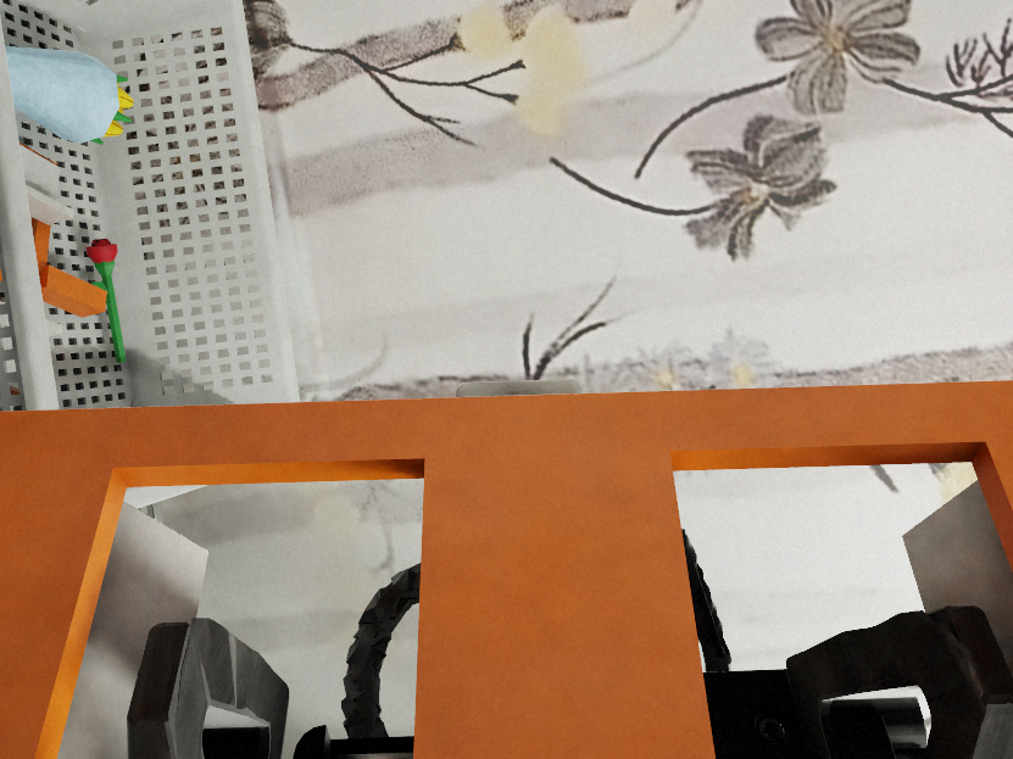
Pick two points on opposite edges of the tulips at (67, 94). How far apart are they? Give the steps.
True size ≈ 5.3 cm
Opposite edges: (64, 140), (71, 51)
Apparent size = √((71 − 64)² + (140 − 51)²) = 89 px
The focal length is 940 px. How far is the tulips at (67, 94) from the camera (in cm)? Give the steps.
Distance from the camera = focal length × true size / apparent size = 940 × 5.3 / 89 = 56.0 cm
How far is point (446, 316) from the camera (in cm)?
69.7
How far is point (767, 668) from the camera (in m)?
0.674
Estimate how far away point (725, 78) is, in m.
0.642
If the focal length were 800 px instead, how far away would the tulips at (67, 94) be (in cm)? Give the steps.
Distance from the camera = focal length × true size / apparent size = 800 × 5.3 / 89 = 47.6 cm
